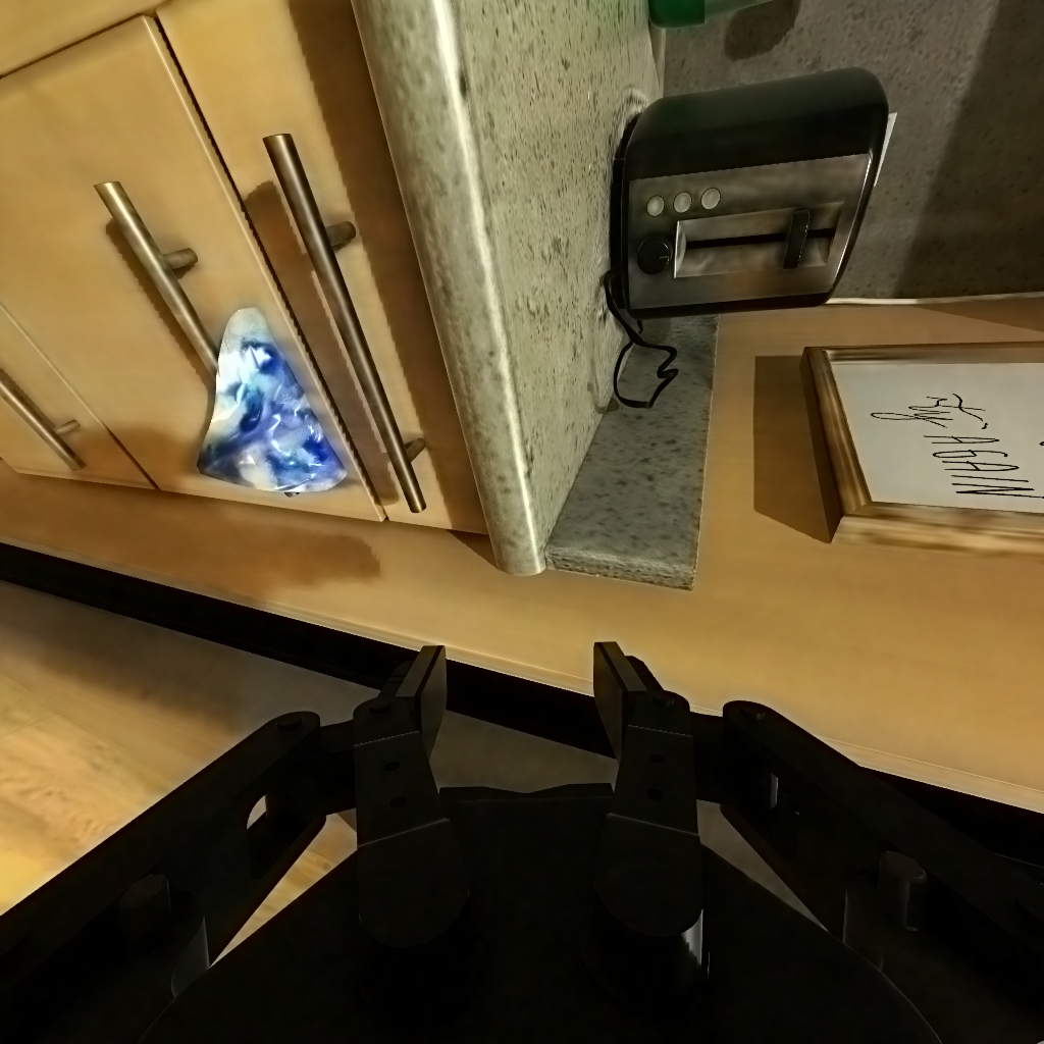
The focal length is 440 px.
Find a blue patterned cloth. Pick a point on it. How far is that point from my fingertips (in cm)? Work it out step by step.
Where the fingertips would meet: pixel (520, 676), depth: about 14.6 cm
Blue patterned cloth: pixel (259, 422), depth: about 30.5 cm
Ahead = object depth - fingertip depth = 30.5 - 14.6 = 15.9 cm
Right of the fingertips: about -18.1 cm
Down from the fingertips: about -12.0 cm
Straight-line distance = sqrt(ahead^2 + right^2 + down^2) = sqrt(15.9^2 + (-18.1)^2 + (-12.0)^2) = 26.9 cm
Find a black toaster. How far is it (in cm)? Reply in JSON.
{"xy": [708, 197], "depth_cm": 33.9}
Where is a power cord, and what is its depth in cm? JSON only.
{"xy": [672, 373], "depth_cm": 30.6}
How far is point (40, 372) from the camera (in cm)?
41.5
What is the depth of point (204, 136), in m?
0.225
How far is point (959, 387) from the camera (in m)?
0.407
